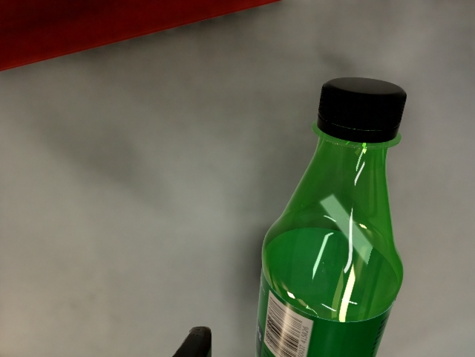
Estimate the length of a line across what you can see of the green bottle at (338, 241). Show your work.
Real size ≈ 5.5 cm
Opposite edges: (265, 236), (396, 246)
Apparent size = √((396 - 265)² + (246 - 236)²) = 131 px
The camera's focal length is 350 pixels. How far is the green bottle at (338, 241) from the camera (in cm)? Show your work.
Distance = focal length × real size / apparent size = 350 × 5.5 / 131 = 14.7 cm
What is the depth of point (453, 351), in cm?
24.3
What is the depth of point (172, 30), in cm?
14.7
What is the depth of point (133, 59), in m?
0.153
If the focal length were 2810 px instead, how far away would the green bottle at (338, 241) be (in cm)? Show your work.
Distance = focal length × real size / apparent size = 2810 × 5.5 / 131 = 118.0 cm
